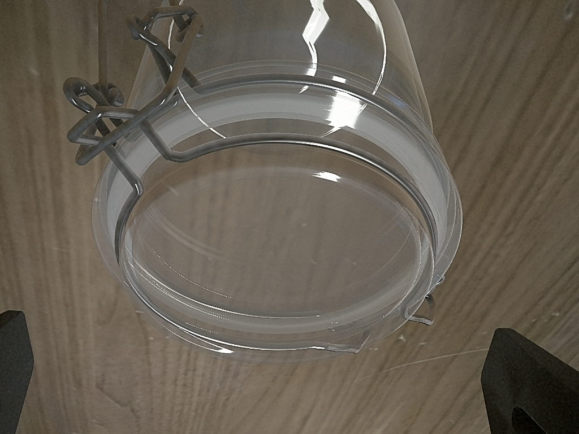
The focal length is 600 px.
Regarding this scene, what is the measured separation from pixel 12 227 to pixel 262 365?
0.14 metres

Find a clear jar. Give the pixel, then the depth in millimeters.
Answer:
(333, 206), 111 millimeters

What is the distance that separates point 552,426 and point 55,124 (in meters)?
0.18

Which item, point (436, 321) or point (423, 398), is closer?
point (436, 321)

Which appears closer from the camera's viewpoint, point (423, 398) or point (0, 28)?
point (0, 28)

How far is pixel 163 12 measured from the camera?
112 mm

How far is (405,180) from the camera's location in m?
0.11

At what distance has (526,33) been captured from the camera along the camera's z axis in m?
0.18

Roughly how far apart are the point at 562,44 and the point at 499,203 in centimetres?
6.9

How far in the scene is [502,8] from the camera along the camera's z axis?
6.99 inches

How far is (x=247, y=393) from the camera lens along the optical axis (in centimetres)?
34.0

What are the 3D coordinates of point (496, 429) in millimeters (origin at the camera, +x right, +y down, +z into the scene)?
(39, 40, 112)

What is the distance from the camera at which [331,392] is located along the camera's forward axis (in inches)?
13.37

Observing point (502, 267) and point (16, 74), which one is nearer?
point (16, 74)

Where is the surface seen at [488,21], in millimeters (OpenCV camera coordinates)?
(60, -59, 181)

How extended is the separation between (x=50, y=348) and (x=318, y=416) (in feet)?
0.52

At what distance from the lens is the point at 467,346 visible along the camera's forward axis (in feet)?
1.01

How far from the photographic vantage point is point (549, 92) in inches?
7.82
